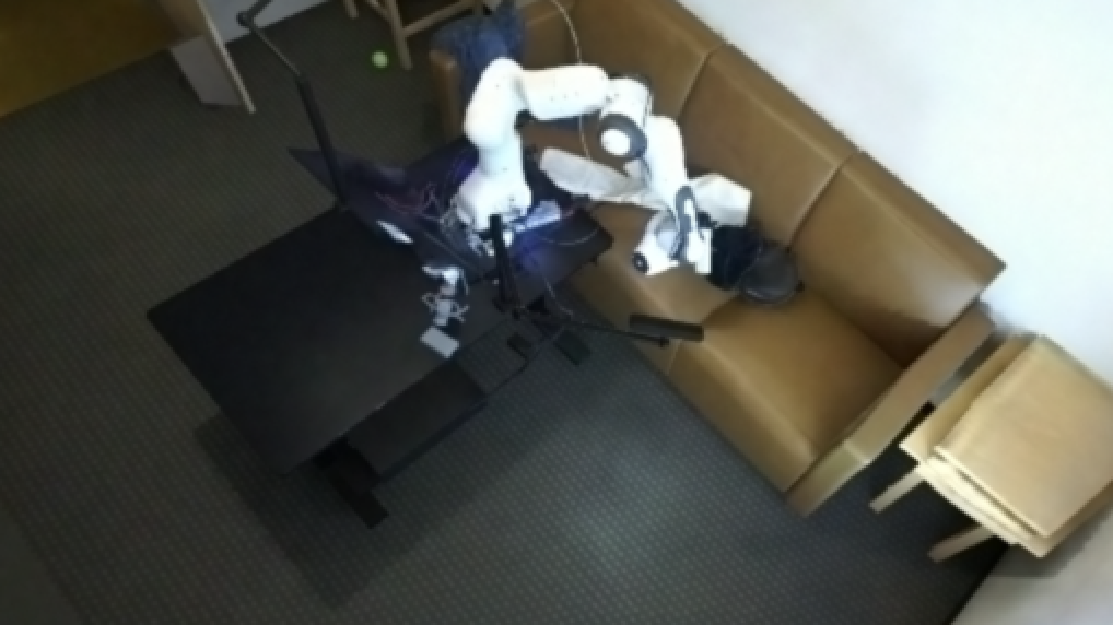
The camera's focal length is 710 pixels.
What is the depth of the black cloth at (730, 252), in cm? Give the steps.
Actual size ~ 23.6 cm
Endpoints: (709, 281), (750, 227)
Size in the image = sqrt((750 - 709)**2 + (281 - 227)**2) = 68 px
Depth = focal length * actual size / size in the image = 710 * 23.6 / 68 = 246.4 cm
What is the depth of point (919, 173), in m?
2.17
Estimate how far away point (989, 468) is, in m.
1.96
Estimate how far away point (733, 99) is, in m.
2.34
